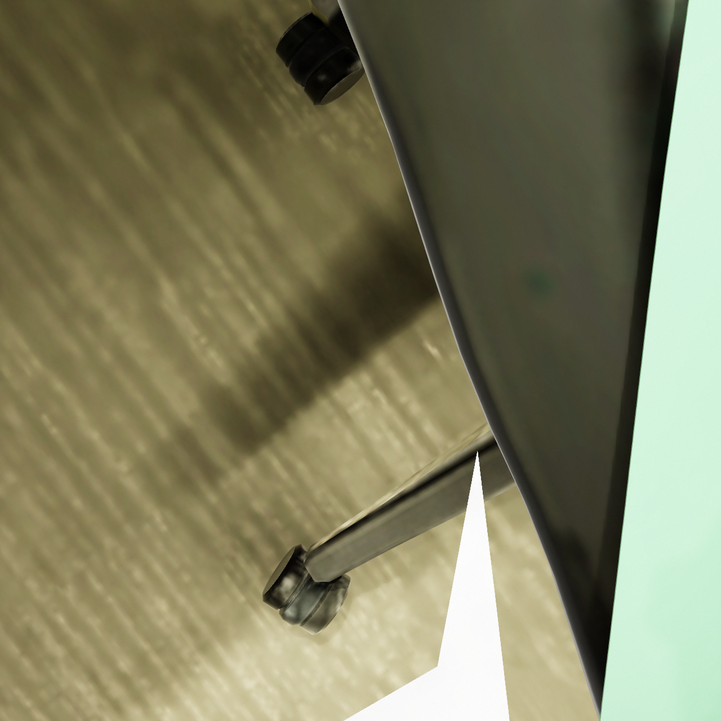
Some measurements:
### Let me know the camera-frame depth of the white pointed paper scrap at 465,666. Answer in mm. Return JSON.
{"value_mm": 89}

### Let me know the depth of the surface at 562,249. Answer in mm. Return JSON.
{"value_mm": 196}

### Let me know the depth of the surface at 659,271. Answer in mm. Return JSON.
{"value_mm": 176}

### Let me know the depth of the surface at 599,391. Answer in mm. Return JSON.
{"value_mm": 198}

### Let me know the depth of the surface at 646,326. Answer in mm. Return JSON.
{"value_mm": 176}

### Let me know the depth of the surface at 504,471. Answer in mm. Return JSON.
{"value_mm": 579}

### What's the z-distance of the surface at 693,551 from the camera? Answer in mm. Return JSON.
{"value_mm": 179}

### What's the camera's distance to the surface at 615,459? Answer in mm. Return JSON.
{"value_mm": 199}

